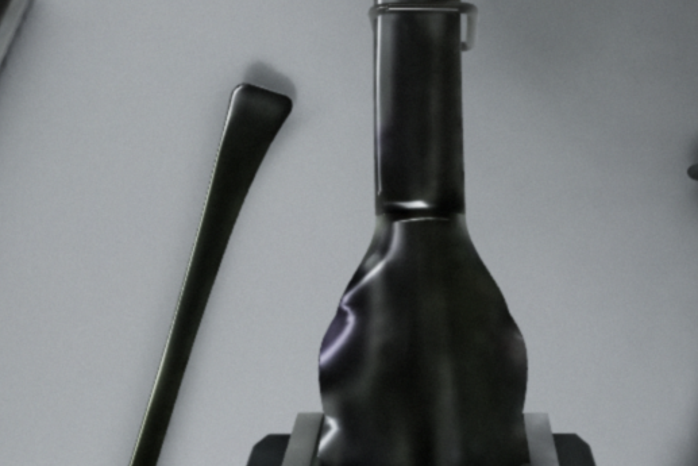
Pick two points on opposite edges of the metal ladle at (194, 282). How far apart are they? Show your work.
Actual size ≈ 12.8 cm
Endpoints: (132, 452), (266, 88)
Apparent size = √((266 − 132)² + (452 − 88)²) = 388 px
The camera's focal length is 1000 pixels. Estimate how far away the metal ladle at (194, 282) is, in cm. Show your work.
Depth = focal length × actual size ÷ apparent size = 1000 × 12.8 ÷ 388 = 33.0 cm
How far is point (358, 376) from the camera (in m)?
0.170
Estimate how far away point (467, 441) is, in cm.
16.6
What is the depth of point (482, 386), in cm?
16.9
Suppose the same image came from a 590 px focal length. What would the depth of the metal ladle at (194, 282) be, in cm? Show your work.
Depth = focal length × actual size ÷ apparent size = 590 × 12.8 ÷ 388 = 19.5 cm
